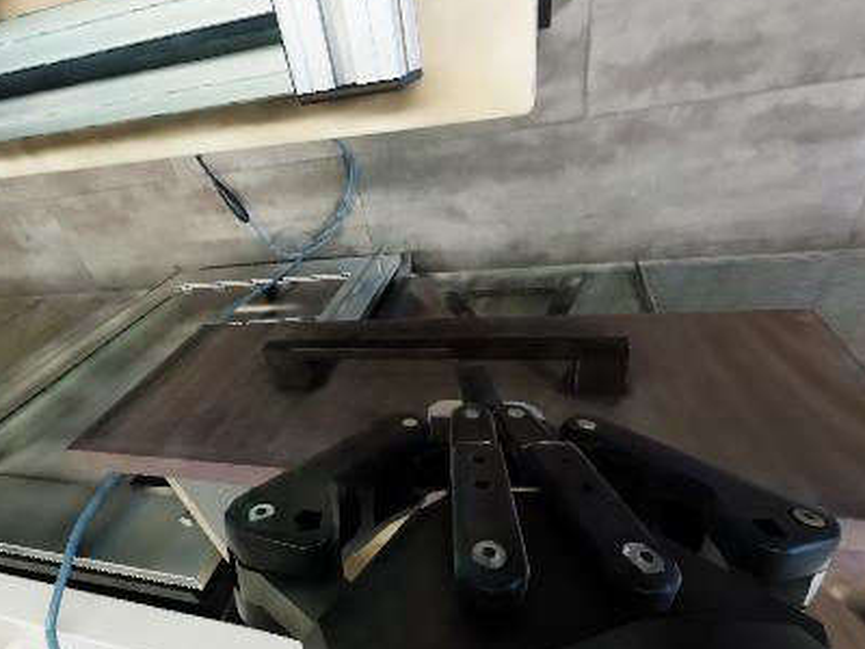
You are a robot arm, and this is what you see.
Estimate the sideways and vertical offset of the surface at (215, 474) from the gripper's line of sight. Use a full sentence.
To line the gripper up with the surface at (215, 474), it should move 134 mm left and 86 mm down.
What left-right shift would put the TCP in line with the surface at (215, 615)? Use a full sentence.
Measured left/right from the fingertips, the surface at (215, 615) sits 209 mm left.
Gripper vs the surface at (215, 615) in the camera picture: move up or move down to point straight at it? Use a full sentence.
In image space, the end effector points at the surface at (215, 615) after moving down.
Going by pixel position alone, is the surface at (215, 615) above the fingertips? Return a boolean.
False.
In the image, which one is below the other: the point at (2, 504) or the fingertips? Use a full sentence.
In the image, the point at (2, 504) is below the fingertips.
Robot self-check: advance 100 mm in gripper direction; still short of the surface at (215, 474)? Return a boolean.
false
